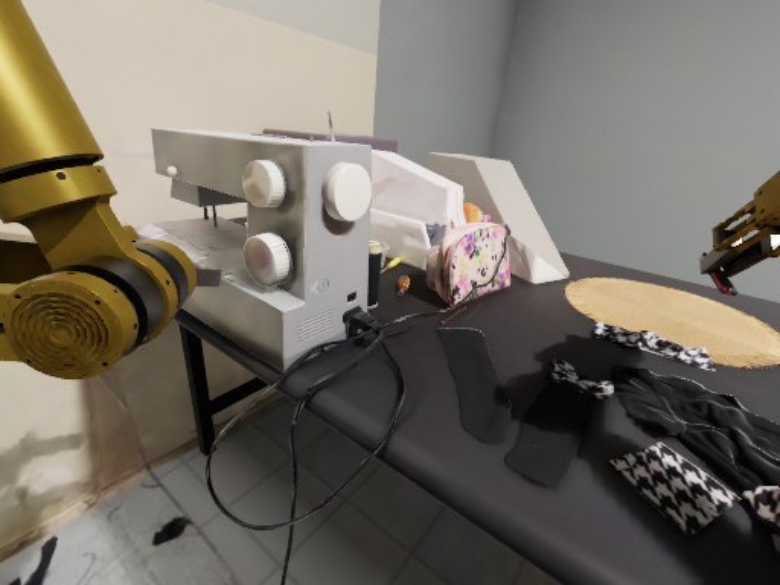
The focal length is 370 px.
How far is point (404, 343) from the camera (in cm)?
57.6
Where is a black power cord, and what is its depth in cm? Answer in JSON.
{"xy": [364, 322], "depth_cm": 54.1}
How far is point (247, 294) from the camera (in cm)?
49.5
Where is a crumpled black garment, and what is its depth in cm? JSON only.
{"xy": [649, 402], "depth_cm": 47.5}
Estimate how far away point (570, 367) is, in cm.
53.8
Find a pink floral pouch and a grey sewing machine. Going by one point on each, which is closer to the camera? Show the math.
Pink floral pouch: at (485, 247), depth ≈ 71.9 cm
Grey sewing machine: at (316, 244), depth ≈ 46.6 cm
Comparison: 46.6 < 71.9
Answer: grey sewing machine
